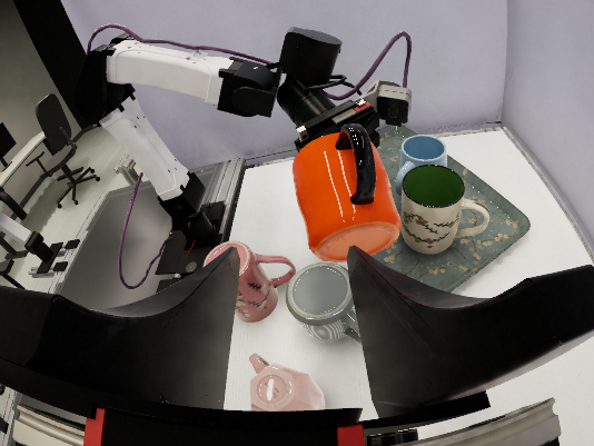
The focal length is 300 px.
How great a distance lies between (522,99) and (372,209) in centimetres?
67.0

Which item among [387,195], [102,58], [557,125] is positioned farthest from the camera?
[557,125]

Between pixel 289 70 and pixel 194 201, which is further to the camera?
pixel 194 201

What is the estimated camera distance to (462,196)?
397 mm

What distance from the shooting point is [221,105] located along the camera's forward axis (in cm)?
37.8

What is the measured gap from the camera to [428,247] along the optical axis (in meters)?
0.462

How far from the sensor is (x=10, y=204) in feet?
1.924

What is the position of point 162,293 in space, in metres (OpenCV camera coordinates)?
(-0.041, 0.021, 0.084)

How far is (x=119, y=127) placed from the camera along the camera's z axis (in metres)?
0.414

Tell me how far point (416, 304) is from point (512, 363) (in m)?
0.036

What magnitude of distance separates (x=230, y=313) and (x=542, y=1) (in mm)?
733

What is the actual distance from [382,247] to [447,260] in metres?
0.273

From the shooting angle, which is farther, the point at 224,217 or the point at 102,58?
the point at 224,217

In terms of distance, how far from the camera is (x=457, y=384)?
0.048 meters

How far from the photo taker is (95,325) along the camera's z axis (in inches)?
1.54

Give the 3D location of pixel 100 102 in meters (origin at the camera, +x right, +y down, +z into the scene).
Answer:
(-0.292, -0.177, 0.360)

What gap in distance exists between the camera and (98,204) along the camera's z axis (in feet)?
3.043
